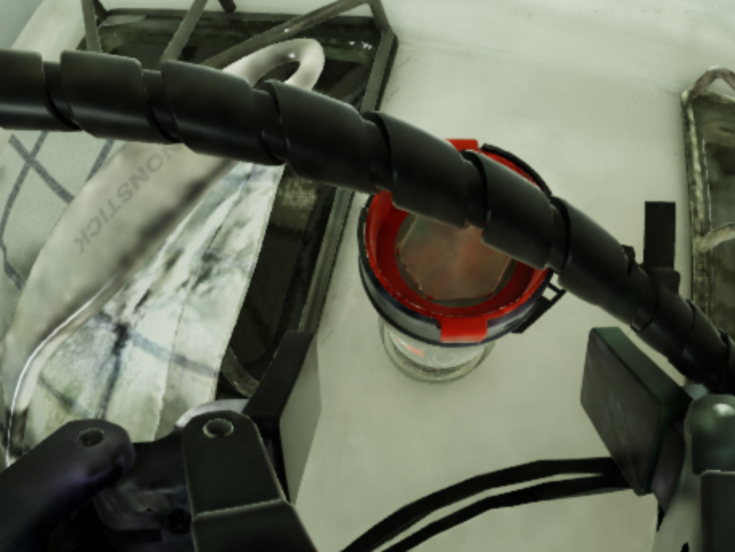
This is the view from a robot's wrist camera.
Compare the depth of the surface at (23, 206) and the surface at (134, 174); which is closer to the camera?
A) the surface at (23, 206) B) the surface at (134, 174)
B
Work out which of the surface at (422, 16) and the surface at (576, 436) is closer to the camera.
A) the surface at (576, 436) B) the surface at (422, 16)
A
Estimate how far from the lens the surface at (652, 475) is.
A) 49mm B) 75mm
B
